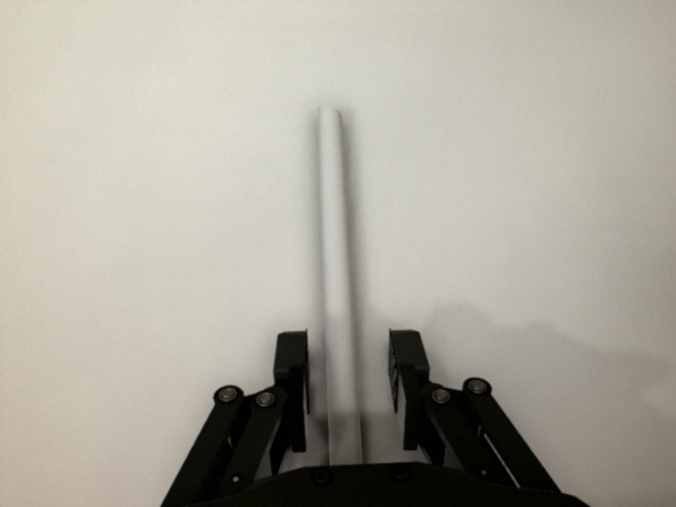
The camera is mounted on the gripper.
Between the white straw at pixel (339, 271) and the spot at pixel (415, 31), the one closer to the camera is the white straw at pixel (339, 271).
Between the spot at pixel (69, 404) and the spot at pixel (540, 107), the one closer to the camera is the spot at pixel (69, 404).
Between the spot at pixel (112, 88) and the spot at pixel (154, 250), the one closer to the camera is the spot at pixel (154, 250).
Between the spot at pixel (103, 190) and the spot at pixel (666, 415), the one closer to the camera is the spot at pixel (666, 415).
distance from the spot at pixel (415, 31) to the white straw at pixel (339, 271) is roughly 5 inches
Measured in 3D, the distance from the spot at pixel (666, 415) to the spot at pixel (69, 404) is 7 inches.
